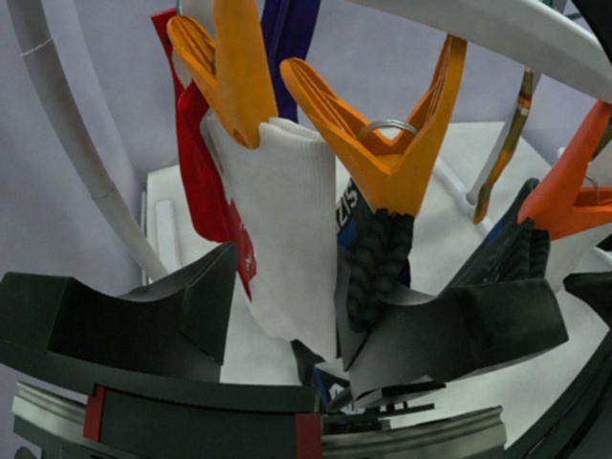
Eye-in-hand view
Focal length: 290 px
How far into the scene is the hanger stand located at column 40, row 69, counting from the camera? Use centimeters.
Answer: 9.8 cm
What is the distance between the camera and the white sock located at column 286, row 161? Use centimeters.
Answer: 9.8 cm
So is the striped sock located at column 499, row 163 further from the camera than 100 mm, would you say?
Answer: Yes
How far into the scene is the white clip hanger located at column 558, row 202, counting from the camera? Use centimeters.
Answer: 7.2 cm
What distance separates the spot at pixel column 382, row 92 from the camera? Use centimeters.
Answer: 60.7 cm
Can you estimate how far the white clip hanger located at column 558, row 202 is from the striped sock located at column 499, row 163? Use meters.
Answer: 0.221 m
